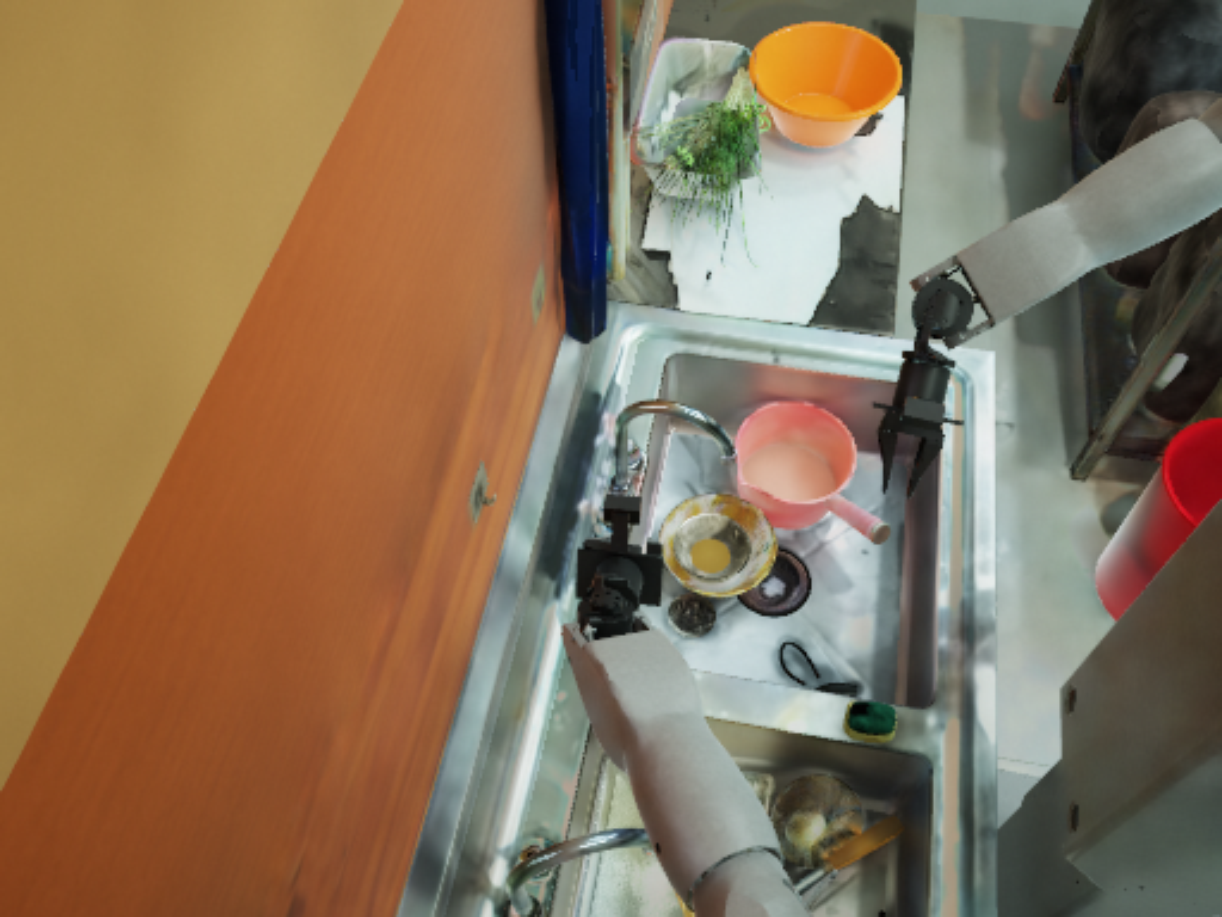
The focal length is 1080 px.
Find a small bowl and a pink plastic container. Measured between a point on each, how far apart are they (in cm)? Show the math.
Small bowl: pixel (712, 550), depth ≈ 162.4 cm
Pink plastic container: pixel (784, 450), depth ≈ 172.3 cm
Offset across the image ≈ 19.5 cm
Depth offset = 172.3 − 162.4 = 9.9 cm
Total distance = √(offset across the image² + depth offset²) = √(19.5² + 9.9²) = 21.9 cm
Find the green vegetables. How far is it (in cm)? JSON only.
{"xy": [741, 101], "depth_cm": 178.2}
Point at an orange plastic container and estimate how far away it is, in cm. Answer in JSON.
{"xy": [817, 96], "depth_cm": 192.9}
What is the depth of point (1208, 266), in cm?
182.6
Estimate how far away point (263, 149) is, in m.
0.572
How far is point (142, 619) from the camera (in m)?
0.523
